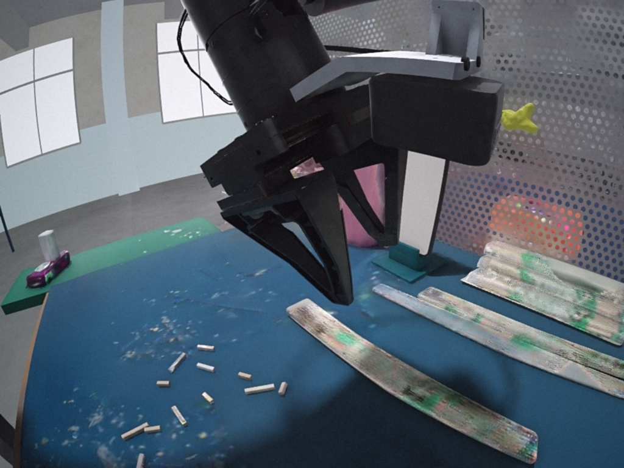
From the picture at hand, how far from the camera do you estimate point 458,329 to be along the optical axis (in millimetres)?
246

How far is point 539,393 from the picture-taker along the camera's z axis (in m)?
0.160

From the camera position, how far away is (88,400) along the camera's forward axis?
0.176 metres

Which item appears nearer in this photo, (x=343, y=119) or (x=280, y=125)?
(x=280, y=125)

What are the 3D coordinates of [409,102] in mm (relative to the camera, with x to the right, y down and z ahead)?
(29, -39, 77)

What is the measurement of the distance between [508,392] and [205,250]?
45.5 cm

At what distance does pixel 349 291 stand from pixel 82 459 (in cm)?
24.1

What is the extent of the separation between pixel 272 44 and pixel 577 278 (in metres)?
0.375

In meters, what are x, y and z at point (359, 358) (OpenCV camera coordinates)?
(0.040, 0.103, 0.223)

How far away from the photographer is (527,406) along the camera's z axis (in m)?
0.154

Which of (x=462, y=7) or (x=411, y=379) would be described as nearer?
(x=462, y=7)

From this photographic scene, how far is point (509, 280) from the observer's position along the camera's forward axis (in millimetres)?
295

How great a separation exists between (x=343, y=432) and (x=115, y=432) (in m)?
0.178

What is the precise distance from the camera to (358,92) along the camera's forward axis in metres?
0.128

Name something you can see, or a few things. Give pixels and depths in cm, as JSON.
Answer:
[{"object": "teal stand", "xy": [395, 264], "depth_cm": 37.4}]

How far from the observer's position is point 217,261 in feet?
1.386

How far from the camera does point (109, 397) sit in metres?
0.184

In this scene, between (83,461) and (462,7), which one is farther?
(83,461)
